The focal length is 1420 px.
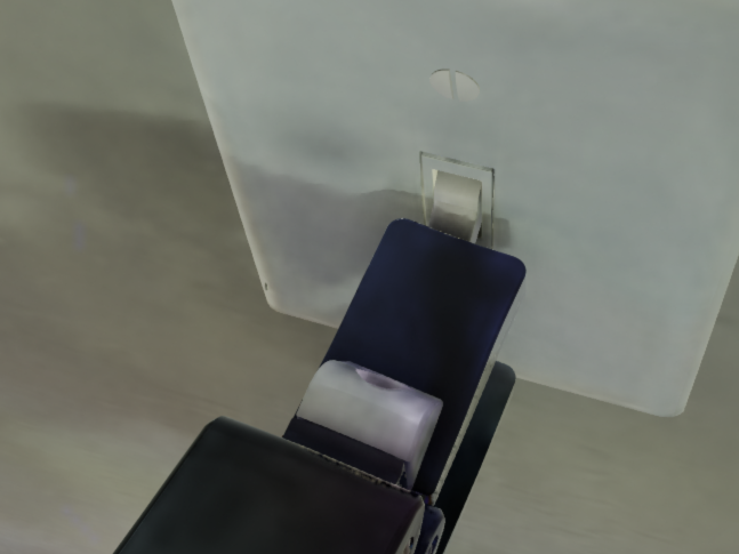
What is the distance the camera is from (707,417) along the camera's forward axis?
10.35 inches

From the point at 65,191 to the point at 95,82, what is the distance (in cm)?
4.8

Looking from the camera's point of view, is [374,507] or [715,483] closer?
[374,507]

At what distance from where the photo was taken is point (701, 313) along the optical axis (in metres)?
0.216

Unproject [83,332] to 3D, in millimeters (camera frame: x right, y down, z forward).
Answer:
(-69, 14, 343)

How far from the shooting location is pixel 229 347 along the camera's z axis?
317 mm

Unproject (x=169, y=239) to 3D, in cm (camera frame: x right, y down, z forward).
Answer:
(-3.9, -0.7, 27.3)

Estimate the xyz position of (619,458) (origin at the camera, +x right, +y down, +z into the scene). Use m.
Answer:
(0.052, 0.038, 0.297)

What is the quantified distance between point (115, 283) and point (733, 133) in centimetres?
16.7

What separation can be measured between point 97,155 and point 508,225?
0.081 meters

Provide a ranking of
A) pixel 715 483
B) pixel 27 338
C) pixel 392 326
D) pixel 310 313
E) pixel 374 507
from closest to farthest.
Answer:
pixel 374 507
pixel 392 326
pixel 310 313
pixel 715 483
pixel 27 338

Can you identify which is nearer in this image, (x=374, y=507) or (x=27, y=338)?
(x=374, y=507)

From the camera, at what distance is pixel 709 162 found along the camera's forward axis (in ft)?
0.581

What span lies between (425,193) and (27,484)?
1.182 ft

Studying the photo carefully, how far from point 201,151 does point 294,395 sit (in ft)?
0.358

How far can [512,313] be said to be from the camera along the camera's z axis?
0.656ft

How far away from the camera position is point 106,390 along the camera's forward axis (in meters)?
0.380

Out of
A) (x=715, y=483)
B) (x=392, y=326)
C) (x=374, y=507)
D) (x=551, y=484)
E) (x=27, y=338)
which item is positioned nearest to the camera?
(x=374, y=507)

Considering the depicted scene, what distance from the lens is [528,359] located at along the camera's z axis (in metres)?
0.250

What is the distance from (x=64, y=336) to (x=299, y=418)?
18.4 cm

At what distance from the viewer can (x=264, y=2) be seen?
178mm

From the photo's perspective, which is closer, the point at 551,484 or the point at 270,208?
the point at 270,208

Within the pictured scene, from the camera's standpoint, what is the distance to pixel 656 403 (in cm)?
25.0
